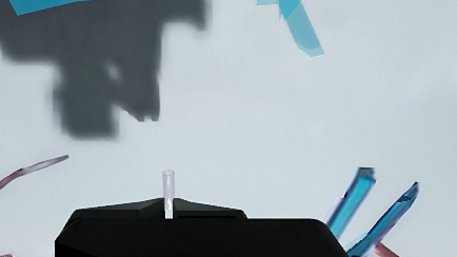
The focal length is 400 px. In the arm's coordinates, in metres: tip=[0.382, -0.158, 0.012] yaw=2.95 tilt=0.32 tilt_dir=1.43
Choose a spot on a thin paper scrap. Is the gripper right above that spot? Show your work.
Thin paper scrap: at (39, 166)
Where the gripper would land: (170, 146)
Error right in the image ≈ -0.076 m
Error up in the image ≈ -0.011 m
Image right, in the arm's axes = (cos(yaw), sin(yaw)) = (cos(2.95), sin(2.95)) = (-0.982, 0.190)
Image up, in the arm's axes = (-sin(yaw), cos(yaw)) = (-0.190, -0.982)
Move = error right × image right + error up × image up = -0.076 × (-0.982, 0.190) + (-0.011) × (-0.190, -0.982) = (0.077, -0.004) m
New position = tip + move = (0.382, -0.158) + (0.077, -0.004) = (0.459, -0.162) m
Length of the move = √(0.077² + (-0.004)²) = 0.077 m
Lined up (within 0.02 m)? 0.077 ≥ 0.02, so no
